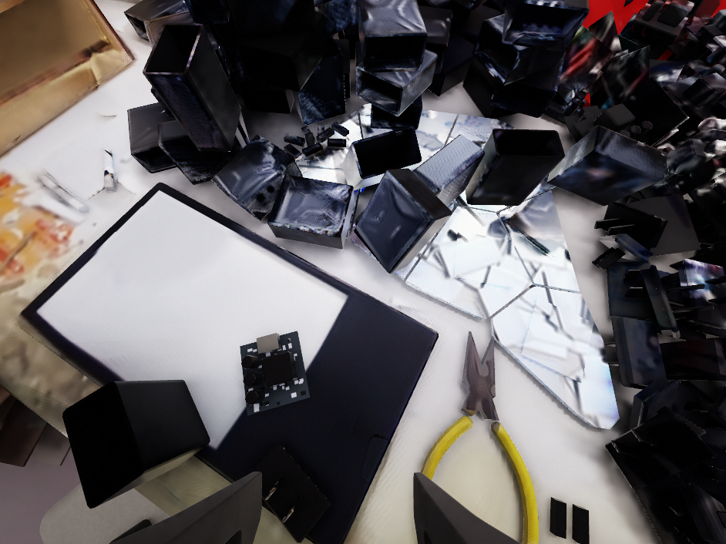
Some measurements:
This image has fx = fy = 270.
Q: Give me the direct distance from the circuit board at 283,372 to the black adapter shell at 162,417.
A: Estimated: 6.0 centimeters.
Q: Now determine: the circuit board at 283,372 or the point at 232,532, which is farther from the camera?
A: the circuit board at 283,372
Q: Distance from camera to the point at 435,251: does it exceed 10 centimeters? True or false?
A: True.
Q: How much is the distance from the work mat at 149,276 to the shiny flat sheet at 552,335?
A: Approximately 28.1 centimeters.
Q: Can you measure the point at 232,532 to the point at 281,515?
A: About 9.3 centimeters, straight-line.
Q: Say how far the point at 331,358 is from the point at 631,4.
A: About 48.2 centimeters apart.
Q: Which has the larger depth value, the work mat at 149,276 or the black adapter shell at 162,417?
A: Farther: the work mat
